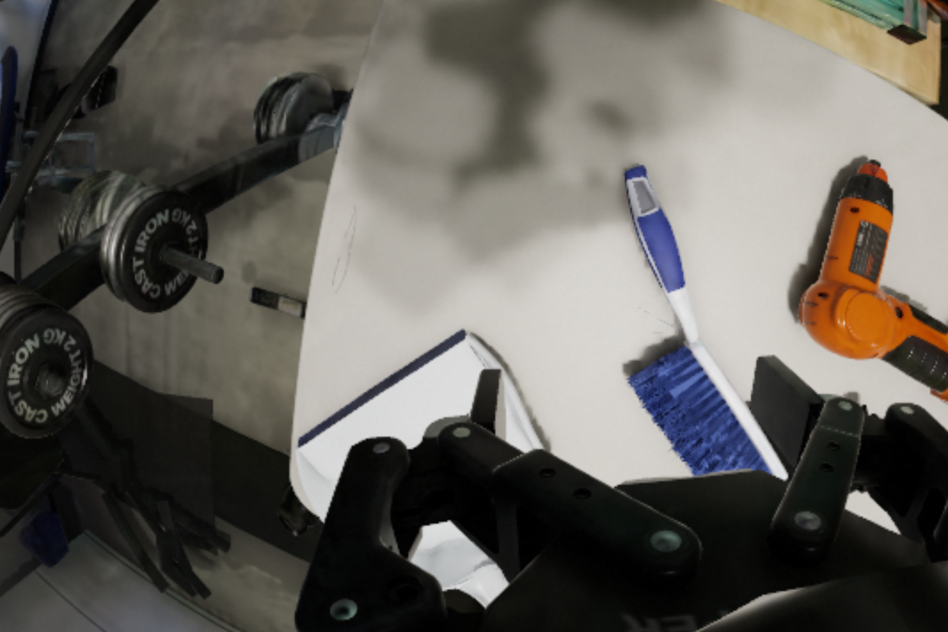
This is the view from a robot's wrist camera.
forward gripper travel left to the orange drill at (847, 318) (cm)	14.2
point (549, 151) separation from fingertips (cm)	26.3
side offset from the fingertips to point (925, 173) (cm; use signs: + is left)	-33.5
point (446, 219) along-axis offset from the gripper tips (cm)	25.3
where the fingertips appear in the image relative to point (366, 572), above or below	above
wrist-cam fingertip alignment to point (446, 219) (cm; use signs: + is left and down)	(+10.3, -2.7)
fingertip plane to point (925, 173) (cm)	21.3
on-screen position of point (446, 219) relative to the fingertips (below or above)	above
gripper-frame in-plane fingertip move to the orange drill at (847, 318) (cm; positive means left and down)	(-20.2, +2.0)
